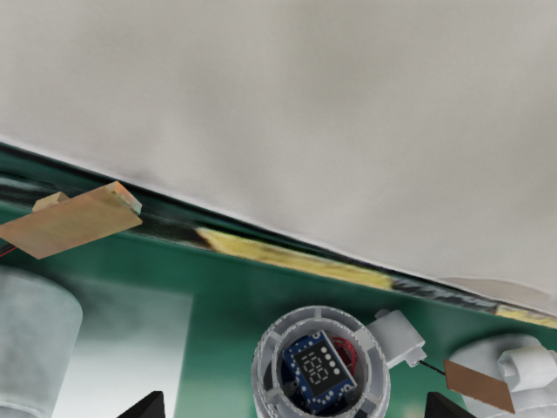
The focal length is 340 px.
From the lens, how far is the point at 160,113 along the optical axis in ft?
0.250

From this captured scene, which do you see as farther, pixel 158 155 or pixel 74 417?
pixel 74 417

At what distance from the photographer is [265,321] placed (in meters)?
0.173

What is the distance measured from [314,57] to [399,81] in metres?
0.020

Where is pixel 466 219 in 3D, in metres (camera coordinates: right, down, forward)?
(0.065, 0.003, 0.117)

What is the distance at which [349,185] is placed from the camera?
9.9 cm

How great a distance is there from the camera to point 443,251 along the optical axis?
131 millimetres

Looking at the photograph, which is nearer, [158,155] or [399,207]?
[158,155]

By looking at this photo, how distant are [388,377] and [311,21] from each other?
136mm

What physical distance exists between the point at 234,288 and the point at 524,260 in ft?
0.401

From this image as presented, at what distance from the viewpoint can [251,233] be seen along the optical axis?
0.114 m

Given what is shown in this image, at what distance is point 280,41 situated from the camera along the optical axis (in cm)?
6.7

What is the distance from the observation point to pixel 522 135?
3.59 inches

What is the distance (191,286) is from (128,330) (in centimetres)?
5.1

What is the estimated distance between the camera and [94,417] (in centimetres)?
27.5

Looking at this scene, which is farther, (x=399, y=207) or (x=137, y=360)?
(x=137, y=360)

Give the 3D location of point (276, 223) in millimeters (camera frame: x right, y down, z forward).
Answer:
(-1, 5, 108)
